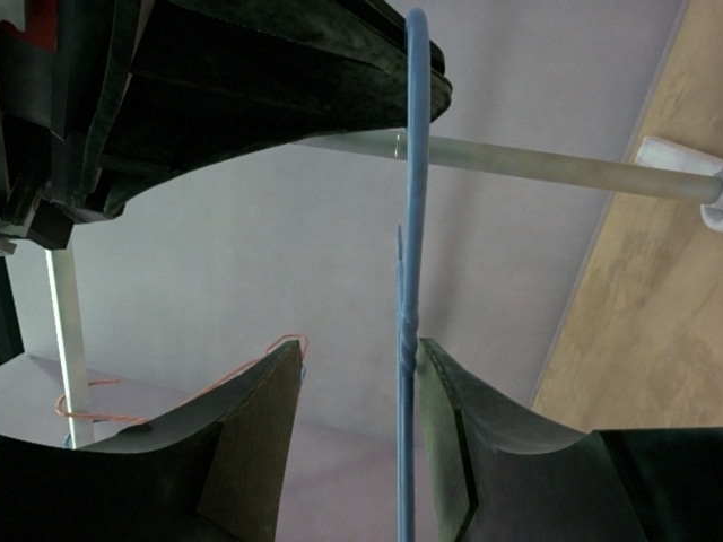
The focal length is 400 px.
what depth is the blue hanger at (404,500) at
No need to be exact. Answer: 13cm
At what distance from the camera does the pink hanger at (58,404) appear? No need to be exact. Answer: 41cm
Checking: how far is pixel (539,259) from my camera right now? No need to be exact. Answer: 58cm
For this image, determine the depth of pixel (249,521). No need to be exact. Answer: 9cm
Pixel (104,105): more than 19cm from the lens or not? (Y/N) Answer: N
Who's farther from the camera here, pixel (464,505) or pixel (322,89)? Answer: pixel (322,89)
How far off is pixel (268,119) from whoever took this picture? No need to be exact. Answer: 12cm
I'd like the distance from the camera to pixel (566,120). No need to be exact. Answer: 51cm
